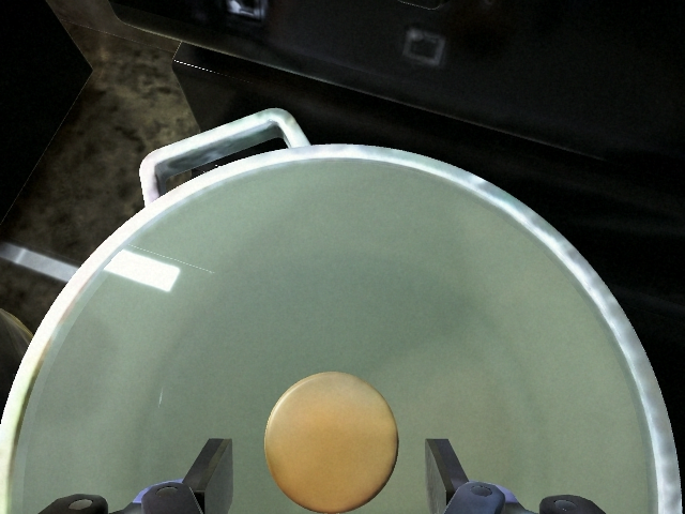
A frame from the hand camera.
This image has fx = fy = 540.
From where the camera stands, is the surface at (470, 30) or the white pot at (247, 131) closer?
the surface at (470, 30)
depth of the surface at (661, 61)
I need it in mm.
178mm
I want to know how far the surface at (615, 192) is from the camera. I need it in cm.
27.0cm
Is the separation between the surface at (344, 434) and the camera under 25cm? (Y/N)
Y
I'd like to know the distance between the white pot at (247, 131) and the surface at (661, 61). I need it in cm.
17.0cm
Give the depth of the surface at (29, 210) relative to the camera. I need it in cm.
43.7cm
